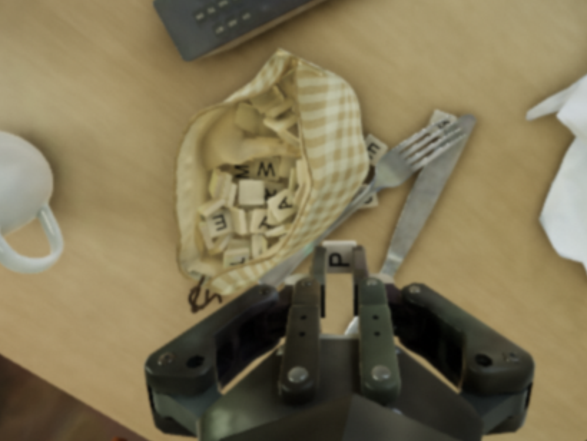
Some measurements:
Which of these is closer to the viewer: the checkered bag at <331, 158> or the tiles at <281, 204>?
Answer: checkered bag
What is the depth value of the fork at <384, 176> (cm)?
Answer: 29.8
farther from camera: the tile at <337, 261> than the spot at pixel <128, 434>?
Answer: No
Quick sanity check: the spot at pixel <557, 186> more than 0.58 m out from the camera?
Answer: No
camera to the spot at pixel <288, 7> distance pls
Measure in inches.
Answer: 9.6
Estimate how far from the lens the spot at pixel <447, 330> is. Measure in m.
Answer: 0.147
